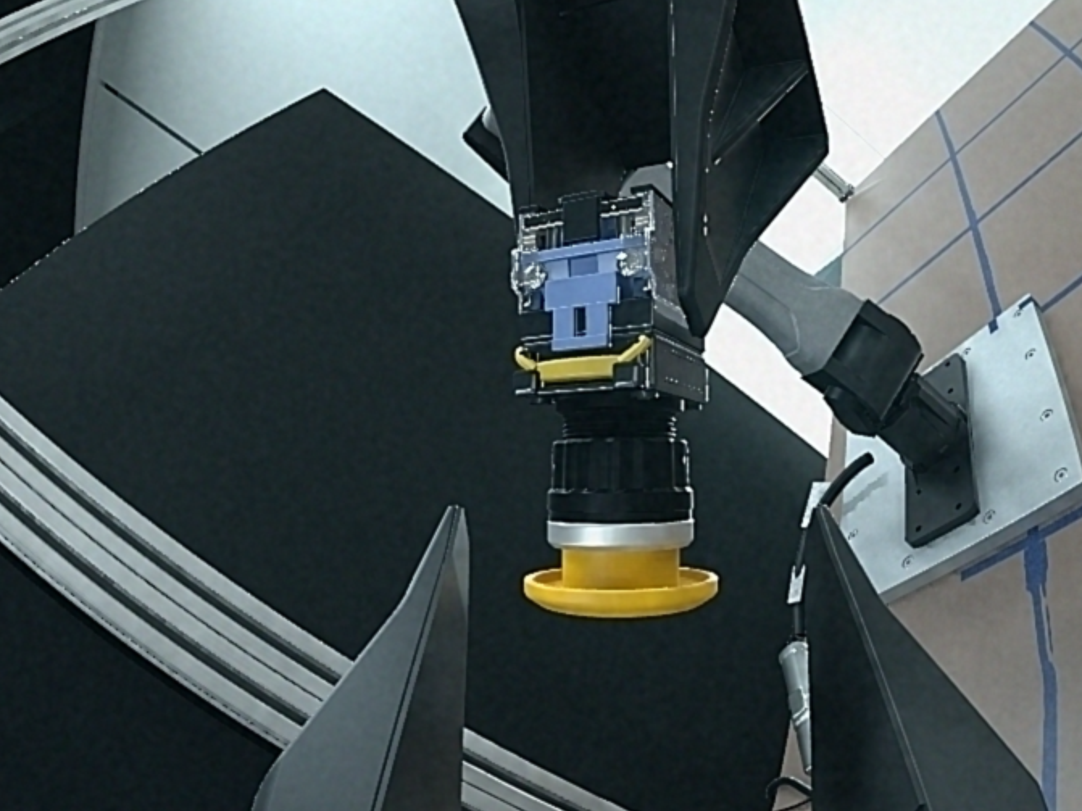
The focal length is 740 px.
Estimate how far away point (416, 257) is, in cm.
129.3
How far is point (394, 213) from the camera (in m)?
1.324
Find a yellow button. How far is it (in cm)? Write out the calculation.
Pixel: (602, 324)
Edge pixels: (601, 190), (621, 617)
Apparent size = √((621 - 601)² + (617 - 190)²) = 427 px
Actual size ≈ 7.9 cm
Distance = focal length × actual size / apparent size = 740 × 7.9 / 427 = 13.7 cm
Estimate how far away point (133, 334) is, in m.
0.881
